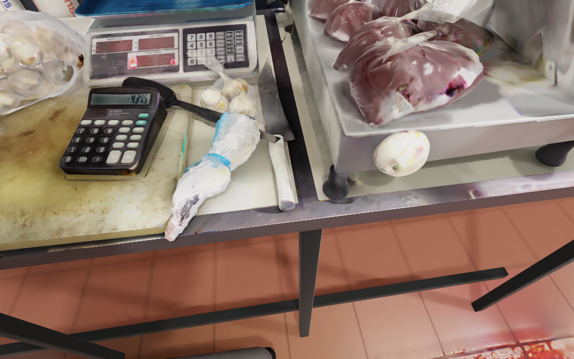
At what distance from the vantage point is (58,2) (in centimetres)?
65.7

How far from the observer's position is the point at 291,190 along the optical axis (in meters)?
0.376

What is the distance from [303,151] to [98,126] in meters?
0.306

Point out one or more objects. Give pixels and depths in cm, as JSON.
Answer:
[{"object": "black calculator", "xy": [102, 137], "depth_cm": 42.1}, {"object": "white handled knife", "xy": [278, 157], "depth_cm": 41.6}, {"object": "meat bag", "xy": [433, 69], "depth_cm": 29.7}]

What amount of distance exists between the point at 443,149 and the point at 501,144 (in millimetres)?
75

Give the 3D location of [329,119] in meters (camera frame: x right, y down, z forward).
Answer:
(0.054, -0.075, 0.370)

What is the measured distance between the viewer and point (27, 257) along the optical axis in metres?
0.363

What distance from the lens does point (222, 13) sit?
0.572 m

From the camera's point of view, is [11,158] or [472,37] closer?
[472,37]

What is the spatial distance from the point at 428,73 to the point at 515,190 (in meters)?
0.225

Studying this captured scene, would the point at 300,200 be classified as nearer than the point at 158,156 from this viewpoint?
Yes

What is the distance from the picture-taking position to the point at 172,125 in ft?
1.530

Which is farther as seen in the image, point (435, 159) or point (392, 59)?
point (435, 159)

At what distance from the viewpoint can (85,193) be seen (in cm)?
38.8

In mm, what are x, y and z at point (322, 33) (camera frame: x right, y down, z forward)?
(56, -232, 465)

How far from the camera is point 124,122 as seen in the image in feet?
1.416

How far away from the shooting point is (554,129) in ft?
1.120

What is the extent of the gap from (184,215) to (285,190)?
12.7 centimetres
